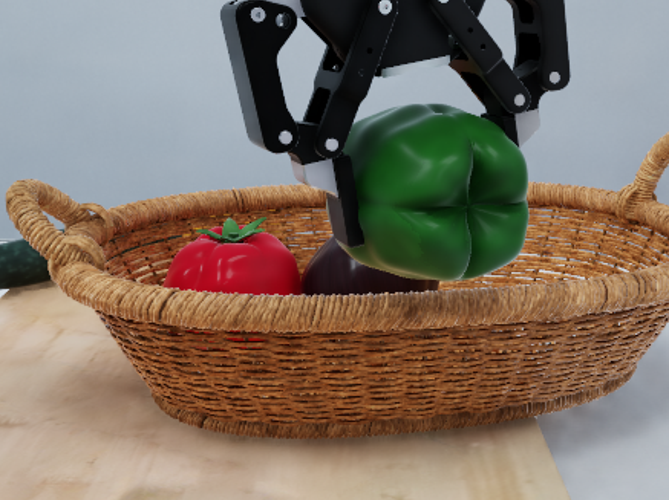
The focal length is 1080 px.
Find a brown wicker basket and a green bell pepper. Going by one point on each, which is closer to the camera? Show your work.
Brown wicker basket: at (499, 384), depth ≈ 53.7 cm
Green bell pepper: at (440, 178), depth ≈ 40.5 cm
Compare the depths: 40.5 < 53.7
Closer to the camera: green bell pepper
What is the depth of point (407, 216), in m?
0.41
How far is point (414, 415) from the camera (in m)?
0.54
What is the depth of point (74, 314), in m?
0.76
